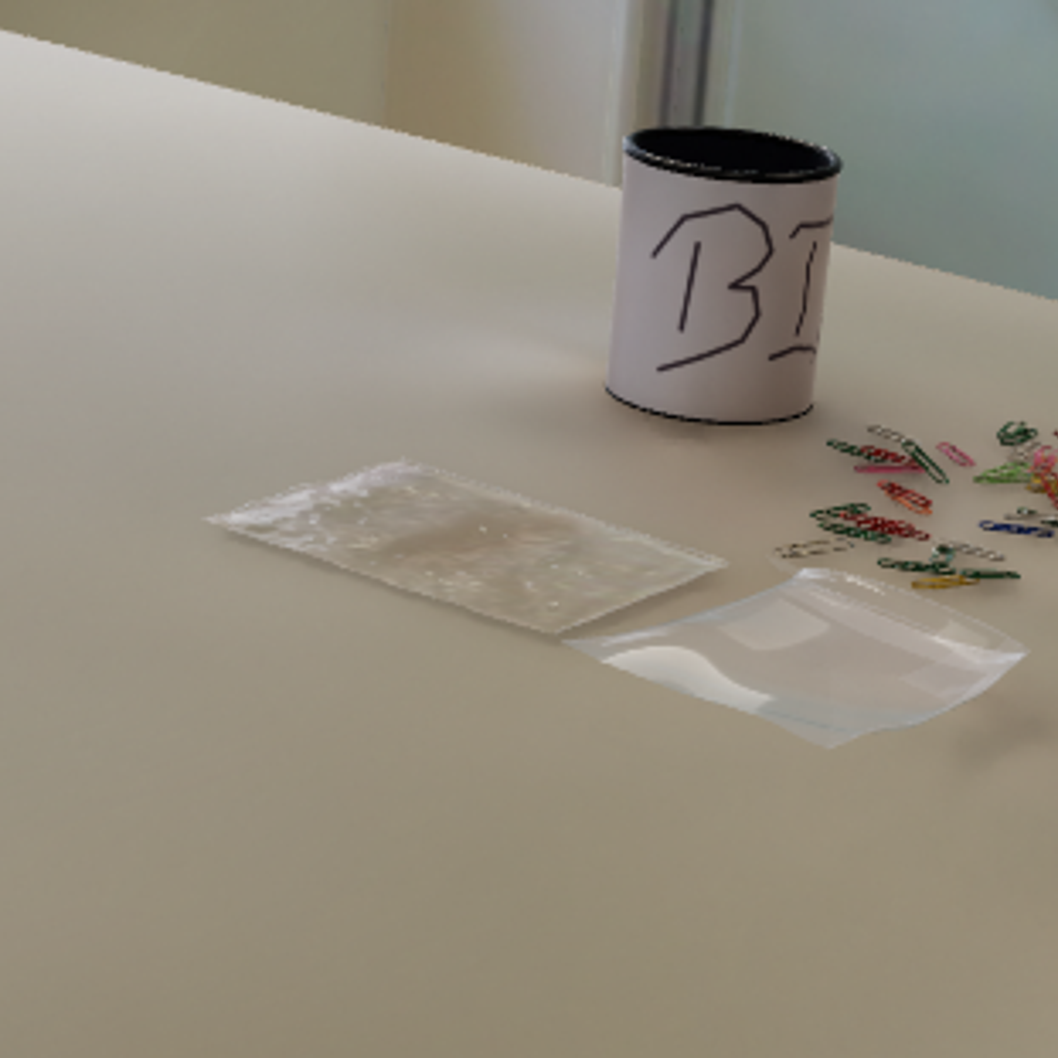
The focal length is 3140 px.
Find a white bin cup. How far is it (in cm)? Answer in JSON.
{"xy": [685, 301], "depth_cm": 118.6}
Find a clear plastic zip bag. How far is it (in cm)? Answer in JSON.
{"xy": [399, 501], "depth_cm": 106.4}
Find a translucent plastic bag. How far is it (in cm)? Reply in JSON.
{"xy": [841, 678], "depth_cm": 88.9}
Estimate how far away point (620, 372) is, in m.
1.213
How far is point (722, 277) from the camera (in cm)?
118.1
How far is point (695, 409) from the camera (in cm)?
119.9
